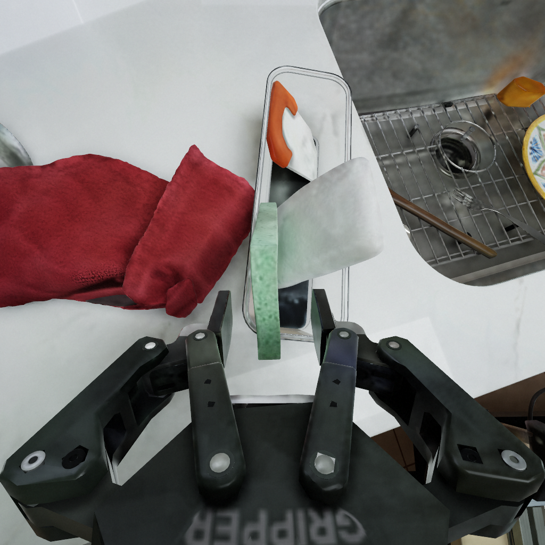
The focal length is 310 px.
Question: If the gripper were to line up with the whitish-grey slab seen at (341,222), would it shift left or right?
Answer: right

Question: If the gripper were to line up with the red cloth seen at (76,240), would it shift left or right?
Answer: left

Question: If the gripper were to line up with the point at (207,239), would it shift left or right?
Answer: left

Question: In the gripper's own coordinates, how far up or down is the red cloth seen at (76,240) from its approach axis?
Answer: up: 1.3 cm

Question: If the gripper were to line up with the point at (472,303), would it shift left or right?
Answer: right

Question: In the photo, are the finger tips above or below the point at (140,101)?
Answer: below

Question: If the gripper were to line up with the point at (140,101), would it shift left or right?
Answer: left

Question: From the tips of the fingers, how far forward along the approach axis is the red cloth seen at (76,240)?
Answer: about 6.4 cm

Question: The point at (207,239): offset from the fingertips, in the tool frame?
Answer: left: 4.9 cm, up: 1.1 cm, forward: 7.2 cm

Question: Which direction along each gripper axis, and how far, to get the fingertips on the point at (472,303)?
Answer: right: 19.1 cm, down: 6.6 cm, forward: 10.5 cm

